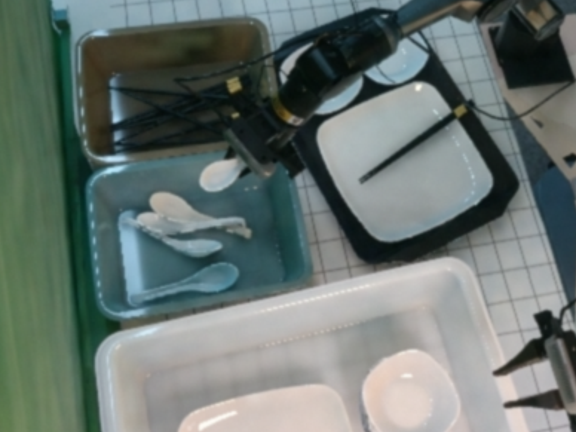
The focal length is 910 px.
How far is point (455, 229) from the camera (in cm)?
142.3
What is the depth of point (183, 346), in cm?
124.2
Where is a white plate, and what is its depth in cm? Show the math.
Pixel: (408, 181)
Opposite edges: (372, 98), (436, 225)
Apparent size = sqrt((436 - 372)^2 + (225 - 98)^2) = 142 px
Physical size: about 23.9 cm
Depth = focal length * physical size / apparent size = 910 * 23.9 / 142 = 153.2 cm
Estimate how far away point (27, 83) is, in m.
1.122
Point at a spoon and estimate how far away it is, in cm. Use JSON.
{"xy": [223, 177], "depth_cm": 130.1}
